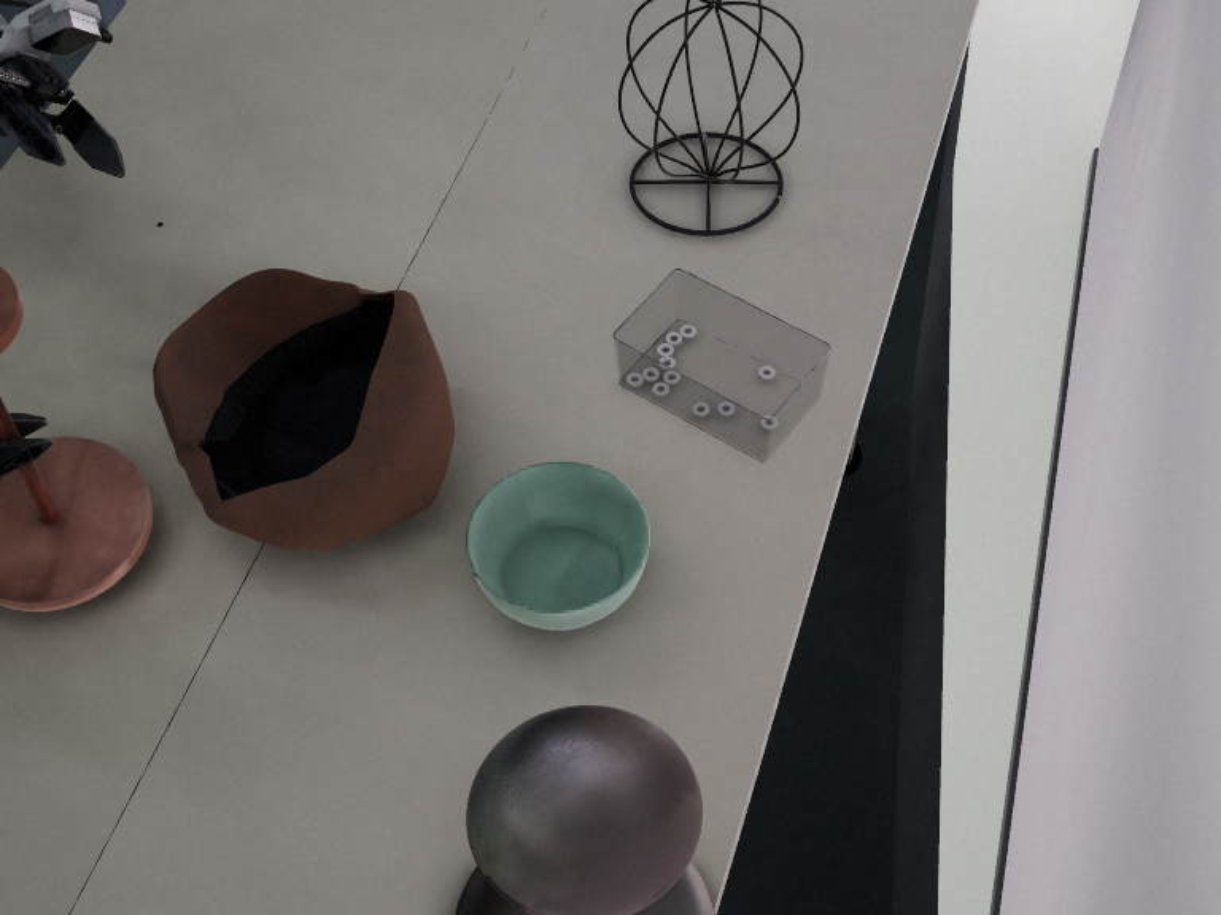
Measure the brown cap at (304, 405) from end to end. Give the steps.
True span: about 20.5 cm
Endpoints: (176, 454), (438, 356)
Span in the image = sqrt((438 - 176)^2 + (454 - 356)^2) = 280 px
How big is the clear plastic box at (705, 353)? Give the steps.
True span: about 15.8 cm
Endpoints: (631, 313), (808, 410)
Span in the image = sqrt((808 - 631)^2 + (410 - 313)^2) = 202 px
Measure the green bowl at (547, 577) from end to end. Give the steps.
True span: about 13.0 cm
Endpoints: (466, 545), (650, 545)
Span in the image = 650 - 466 = 184 px
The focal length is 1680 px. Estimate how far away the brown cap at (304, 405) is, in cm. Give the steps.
Depth = focal length * true span / span in the image = 1680 * 20.5 / 280 = 123.0 cm
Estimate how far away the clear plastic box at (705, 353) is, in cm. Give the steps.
Depth = focal length * true span / span in the image = 1680 * 15.8 / 202 = 131.4 cm
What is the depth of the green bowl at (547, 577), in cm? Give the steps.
Depth = focal length * true span / span in the image = 1680 * 13.0 / 184 = 118.7 cm
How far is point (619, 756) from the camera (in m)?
0.904
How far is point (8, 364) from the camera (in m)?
1.375
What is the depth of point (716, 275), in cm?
141.5
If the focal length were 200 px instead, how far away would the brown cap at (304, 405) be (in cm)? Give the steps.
Depth = focal length * true span / span in the image = 200 * 20.5 / 280 = 14.6 cm
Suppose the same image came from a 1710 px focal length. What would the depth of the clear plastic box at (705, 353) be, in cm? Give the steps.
Depth = focal length * true span / span in the image = 1710 * 15.8 / 202 = 133.8 cm
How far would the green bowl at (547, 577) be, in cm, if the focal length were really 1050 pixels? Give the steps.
Depth = focal length * true span / span in the image = 1050 * 13.0 / 184 = 74.2 cm
